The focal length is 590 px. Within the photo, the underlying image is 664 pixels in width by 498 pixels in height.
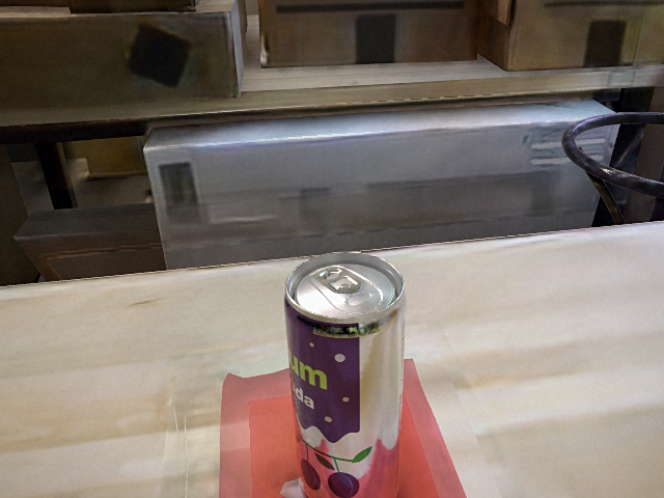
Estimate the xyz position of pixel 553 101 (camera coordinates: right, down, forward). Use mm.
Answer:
(435, -290, 1142)

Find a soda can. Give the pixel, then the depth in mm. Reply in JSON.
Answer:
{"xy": [337, 368], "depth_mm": 241}

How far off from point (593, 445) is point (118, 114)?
35.95 inches

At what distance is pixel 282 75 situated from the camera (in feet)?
3.621

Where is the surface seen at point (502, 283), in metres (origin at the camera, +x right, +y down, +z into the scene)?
(0.143, 0.029, 0.488)

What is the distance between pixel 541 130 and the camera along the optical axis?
1.058 m

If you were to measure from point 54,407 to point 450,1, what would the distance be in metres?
1.010

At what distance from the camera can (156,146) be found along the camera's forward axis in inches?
39.21

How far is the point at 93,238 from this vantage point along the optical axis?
132.6cm

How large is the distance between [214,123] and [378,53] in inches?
13.72

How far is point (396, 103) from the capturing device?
1107 millimetres

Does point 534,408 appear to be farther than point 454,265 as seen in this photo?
No

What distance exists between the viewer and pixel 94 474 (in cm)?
33.8

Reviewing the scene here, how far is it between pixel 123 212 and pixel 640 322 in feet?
3.926

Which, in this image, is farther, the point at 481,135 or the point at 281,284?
the point at 481,135

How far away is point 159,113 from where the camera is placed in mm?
1019

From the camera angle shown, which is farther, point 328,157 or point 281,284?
point 328,157

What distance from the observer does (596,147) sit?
1.093m
